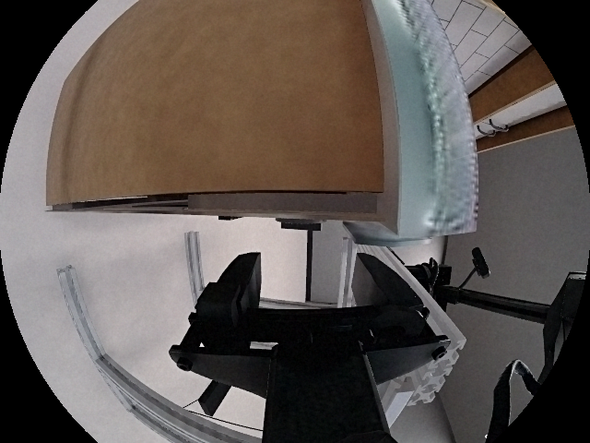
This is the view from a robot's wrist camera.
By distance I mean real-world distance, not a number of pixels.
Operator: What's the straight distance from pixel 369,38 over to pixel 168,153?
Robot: 11.4 cm
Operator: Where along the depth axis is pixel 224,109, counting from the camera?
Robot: 7.9 cm
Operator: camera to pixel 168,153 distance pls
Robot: 8.8 cm
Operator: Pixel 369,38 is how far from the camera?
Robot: 6.2 cm
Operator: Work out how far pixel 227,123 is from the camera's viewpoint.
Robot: 8.0 cm
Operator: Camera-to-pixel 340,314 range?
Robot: 7.3 cm
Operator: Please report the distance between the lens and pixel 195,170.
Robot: 8.6 cm
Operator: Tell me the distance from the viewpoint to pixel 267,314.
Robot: 7.3 cm
